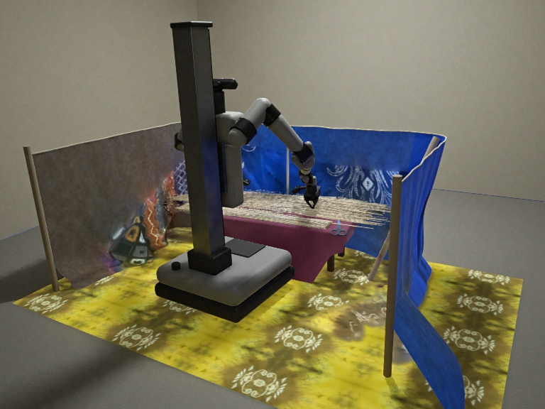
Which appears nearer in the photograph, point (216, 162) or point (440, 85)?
point (216, 162)

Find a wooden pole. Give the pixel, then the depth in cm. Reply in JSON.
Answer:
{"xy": [387, 243], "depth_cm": 229.3}

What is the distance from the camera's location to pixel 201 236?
6.664ft

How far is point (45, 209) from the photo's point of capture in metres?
2.246

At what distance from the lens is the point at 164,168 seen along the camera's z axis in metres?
2.889

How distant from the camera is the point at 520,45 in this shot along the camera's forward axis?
124.30 inches

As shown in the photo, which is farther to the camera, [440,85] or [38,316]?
[440,85]

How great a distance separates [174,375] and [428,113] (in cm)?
275.7

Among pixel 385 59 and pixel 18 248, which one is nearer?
pixel 18 248

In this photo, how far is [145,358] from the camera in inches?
71.77

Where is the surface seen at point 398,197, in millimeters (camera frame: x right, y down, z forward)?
(387, -23, 1447)

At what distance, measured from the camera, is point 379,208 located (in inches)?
96.19

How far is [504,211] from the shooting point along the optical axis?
10.487 feet

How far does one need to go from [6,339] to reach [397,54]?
122.81 inches

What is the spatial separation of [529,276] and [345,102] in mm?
2083

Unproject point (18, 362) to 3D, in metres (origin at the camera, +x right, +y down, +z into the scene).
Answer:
(-0.984, 0.612, 1.826)

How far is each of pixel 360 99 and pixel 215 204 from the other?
2222 mm

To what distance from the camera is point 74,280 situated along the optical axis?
237.4cm
